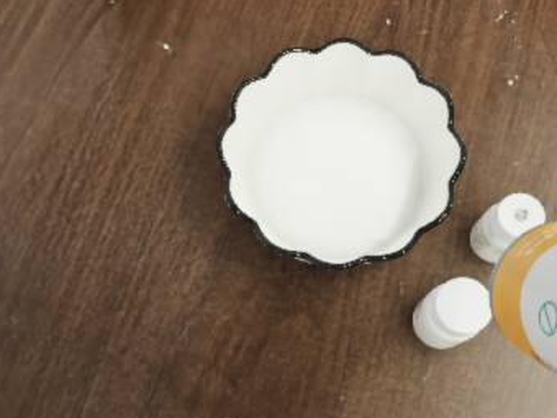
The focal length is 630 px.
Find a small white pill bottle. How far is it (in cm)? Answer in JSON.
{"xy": [426, 322], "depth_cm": 33.9}
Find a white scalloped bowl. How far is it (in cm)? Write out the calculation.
Position in the image: (361, 181)
Edge pixels: (224, 177), (455, 130)
Size in the image = √((455 − 224)² + (177 − 130)²) = 236 px
True size ≈ 13.5 cm
Depth = focal length × true size ÷ size in the image = 630 × 13.5 ÷ 236 = 36.0 cm
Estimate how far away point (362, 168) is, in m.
0.393
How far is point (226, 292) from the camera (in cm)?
38.5
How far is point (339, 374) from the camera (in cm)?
37.1
